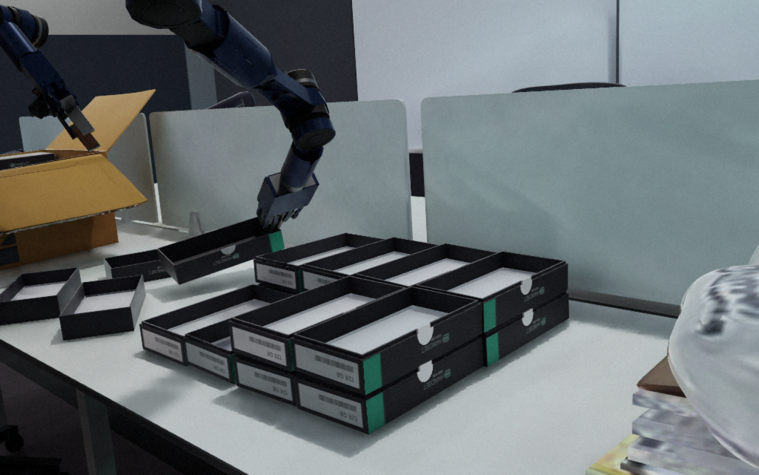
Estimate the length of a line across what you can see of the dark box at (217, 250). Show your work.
Real span ≈ 21.6 cm
Opposite edges: (163, 268), (280, 230)
Span in pixels = √((280 − 163)² + (268 − 230)²) = 123 px
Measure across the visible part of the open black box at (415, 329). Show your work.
Real span ≈ 21.8 cm
Opposite edges: (305, 374), (480, 303)
Span in pixels = √((480 − 305)² + (374 − 303)²) = 189 px
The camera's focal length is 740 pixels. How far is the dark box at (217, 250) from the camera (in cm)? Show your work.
Depth = focal length × real span / span in pixels = 740 × 21.6 / 123 = 130.0 cm
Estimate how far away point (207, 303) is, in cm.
108.3
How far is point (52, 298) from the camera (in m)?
1.189
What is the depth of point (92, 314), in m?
1.084
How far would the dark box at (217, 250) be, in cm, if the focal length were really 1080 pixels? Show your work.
Depth = focal length × real span / span in pixels = 1080 × 21.6 / 123 = 189.7 cm
